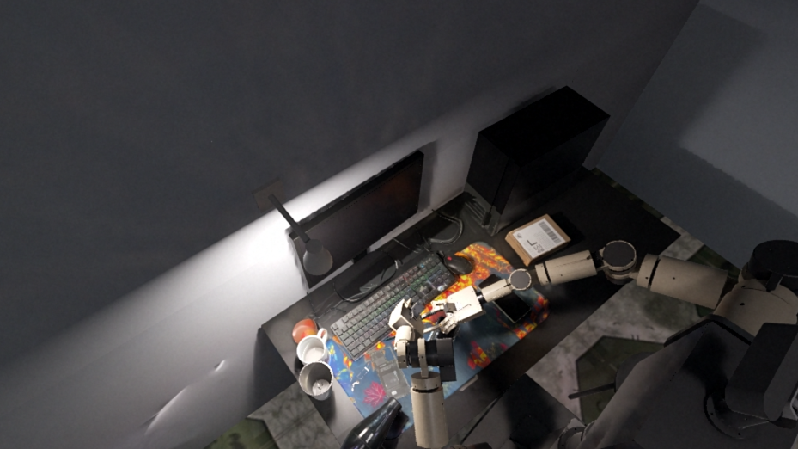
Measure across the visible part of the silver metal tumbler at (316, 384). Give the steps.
True size ~ 10.1 cm
Opposite edges: (316, 361), (316, 398)
Size in the image = 398 - 361 = 37 px
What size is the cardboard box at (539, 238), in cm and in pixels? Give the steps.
True size ~ 18.2 cm
Opposite edges: (514, 251), (560, 228)
Size in the image = sqrt((560 - 514)**2 + (251 - 228)**2) = 51 px
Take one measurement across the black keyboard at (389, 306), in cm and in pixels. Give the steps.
True size ~ 43.1 cm
Opposite edges: (342, 343), (445, 265)
Size in the image = sqrt((445 - 342)**2 + (343 - 265)**2) = 129 px
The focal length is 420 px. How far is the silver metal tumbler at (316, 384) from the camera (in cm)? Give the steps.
Distance = focal length * true size / size in the image = 420 * 10.1 / 37 = 114.6 cm
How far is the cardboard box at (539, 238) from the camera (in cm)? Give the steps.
Distance = focal length * true size / size in the image = 420 * 18.2 / 51 = 149.9 cm
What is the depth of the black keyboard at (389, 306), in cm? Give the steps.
Distance = focal length * true size / size in the image = 420 * 43.1 / 129 = 140.3 cm
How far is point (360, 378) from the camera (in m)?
1.26
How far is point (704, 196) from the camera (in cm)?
219.0
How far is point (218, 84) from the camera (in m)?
0.71
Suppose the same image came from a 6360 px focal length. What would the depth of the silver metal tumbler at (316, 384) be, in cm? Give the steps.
Distance = focal length * true size / size in the image = 6360 * 10.1 / 37 = 1736.1 cm
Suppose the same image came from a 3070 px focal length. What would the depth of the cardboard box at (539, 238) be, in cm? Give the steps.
Distance = focal length * true size / size in the image = 3070 * 18.2 / 51 = 1095.6 cm
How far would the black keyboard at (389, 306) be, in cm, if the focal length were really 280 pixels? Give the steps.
Distance = focal length * true size / size in the image = 280 * 43.1 / 129 = 93.6 cm
